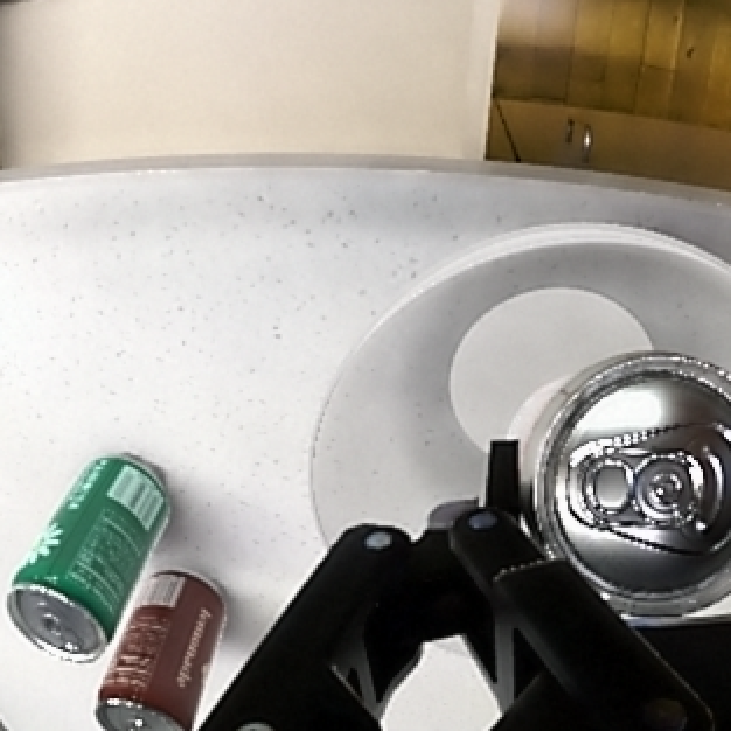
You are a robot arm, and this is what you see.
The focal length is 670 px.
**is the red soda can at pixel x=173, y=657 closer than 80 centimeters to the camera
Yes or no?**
yes

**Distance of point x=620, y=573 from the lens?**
Somewhere near 12.3 centimeters.

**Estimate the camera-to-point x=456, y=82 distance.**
40.1 centimeters from the camera.

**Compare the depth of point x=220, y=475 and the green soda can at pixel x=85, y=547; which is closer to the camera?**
The nearer one is the green soda can at pixel x=85, y=547.

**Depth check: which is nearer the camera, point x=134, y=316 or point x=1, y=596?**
Point x=134, y=316 sits closer.

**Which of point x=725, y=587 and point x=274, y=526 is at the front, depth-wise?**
Point x=725, y=587, I think.

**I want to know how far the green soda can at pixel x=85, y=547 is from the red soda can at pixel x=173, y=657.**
Around 8.8 centimeters, point to point.

